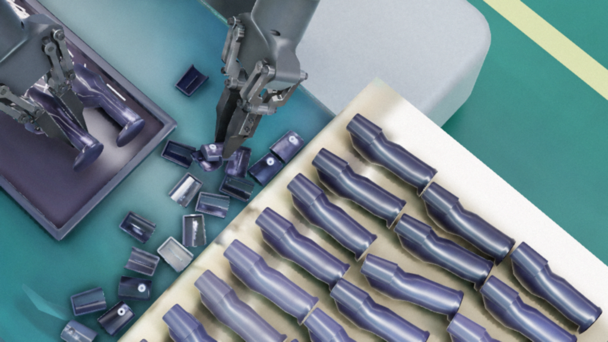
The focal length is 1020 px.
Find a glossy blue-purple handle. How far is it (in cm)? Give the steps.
Position in the image: (254, 264)
Opposite edges: (259, 293), (276, 270)
Size in the image = sqrt((276 - 259)^2 + (293 - 270)^2) = 29 px
Real size: about 2.5 cm
Depth = focal length * real size / size in the image = 1020 * 2.5 / 29 = 87.9 cm
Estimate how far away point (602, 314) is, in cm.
91.5
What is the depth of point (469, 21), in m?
1.610
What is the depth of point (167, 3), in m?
1.018
